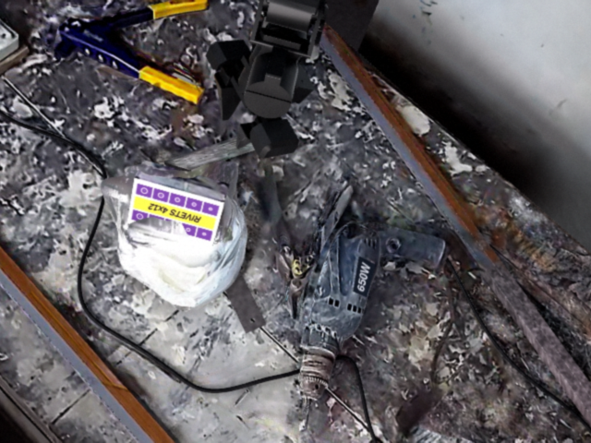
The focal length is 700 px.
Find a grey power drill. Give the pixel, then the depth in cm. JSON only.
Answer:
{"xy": [336, 282], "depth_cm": 95.3}

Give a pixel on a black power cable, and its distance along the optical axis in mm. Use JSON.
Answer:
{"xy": [106, 328], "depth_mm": 928}

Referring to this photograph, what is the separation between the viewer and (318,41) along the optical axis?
84.5cm

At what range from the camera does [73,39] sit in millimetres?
1098

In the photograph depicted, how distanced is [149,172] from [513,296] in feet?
1.843

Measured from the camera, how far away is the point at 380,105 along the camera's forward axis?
1158 millimetres

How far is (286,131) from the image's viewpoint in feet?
3.098

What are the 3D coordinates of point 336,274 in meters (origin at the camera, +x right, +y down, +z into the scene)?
(0.056, 0.072, 0.958)

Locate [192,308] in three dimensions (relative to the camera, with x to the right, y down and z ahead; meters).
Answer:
(-0.138, 0.117, 0.939)

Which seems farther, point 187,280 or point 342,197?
point 342,197

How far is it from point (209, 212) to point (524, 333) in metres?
0.503

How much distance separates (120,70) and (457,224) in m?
0.575

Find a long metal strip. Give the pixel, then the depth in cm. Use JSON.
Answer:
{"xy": [140, 429], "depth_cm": 86.9}

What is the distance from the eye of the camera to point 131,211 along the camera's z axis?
911 mm

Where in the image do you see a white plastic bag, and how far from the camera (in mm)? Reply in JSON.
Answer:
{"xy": [180, 272], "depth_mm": 909}

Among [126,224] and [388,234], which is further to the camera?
[388,234]

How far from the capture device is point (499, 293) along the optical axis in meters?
1.057

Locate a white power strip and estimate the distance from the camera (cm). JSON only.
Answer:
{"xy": [0, 55], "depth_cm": 104.9}

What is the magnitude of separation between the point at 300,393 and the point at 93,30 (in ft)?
2.135

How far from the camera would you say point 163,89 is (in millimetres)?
1104

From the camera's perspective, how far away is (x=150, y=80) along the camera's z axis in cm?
109.9

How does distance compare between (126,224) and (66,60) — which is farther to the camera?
(66,60)
